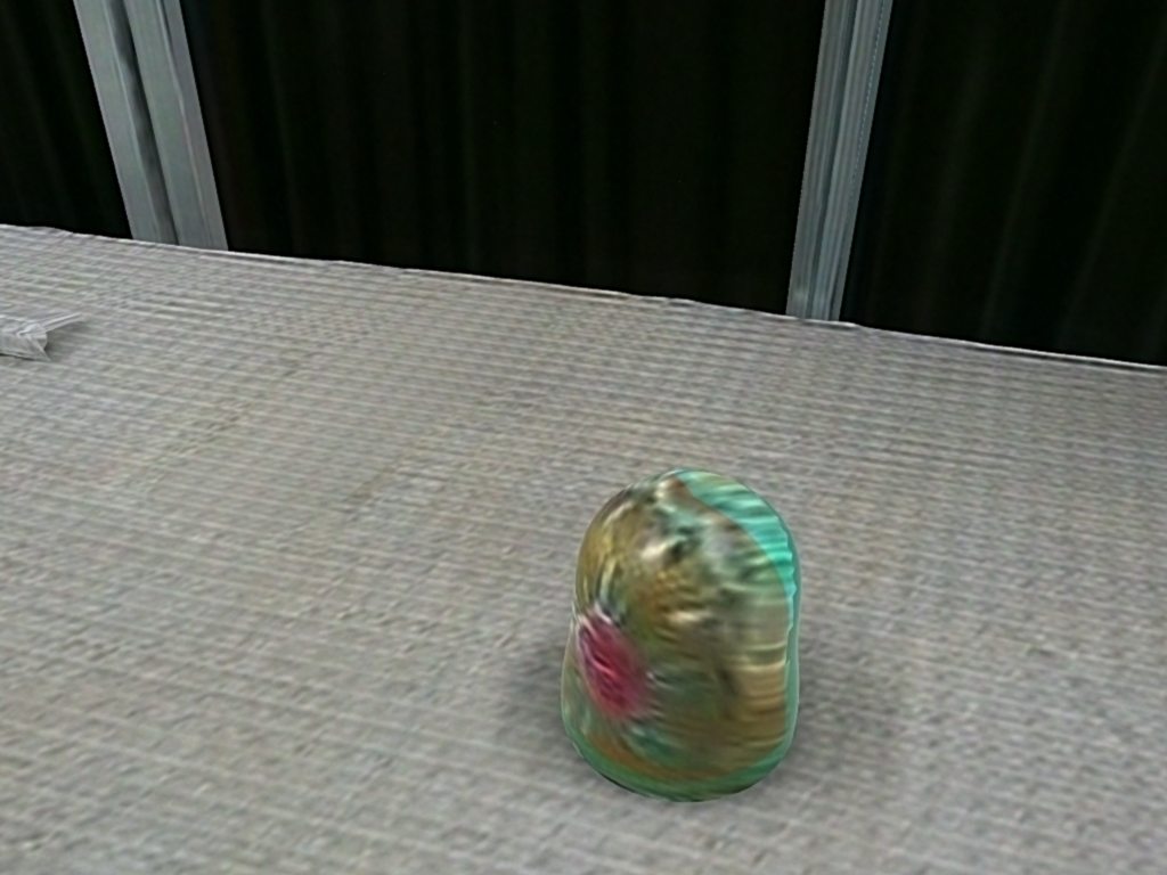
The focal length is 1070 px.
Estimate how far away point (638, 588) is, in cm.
23.3
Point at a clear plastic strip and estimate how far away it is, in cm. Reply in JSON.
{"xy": [32, 332], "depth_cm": 41.9}
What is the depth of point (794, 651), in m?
0.255
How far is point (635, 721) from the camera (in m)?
0.247
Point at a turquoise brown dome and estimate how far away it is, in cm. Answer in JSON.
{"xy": [700, 548], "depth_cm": 23.2}
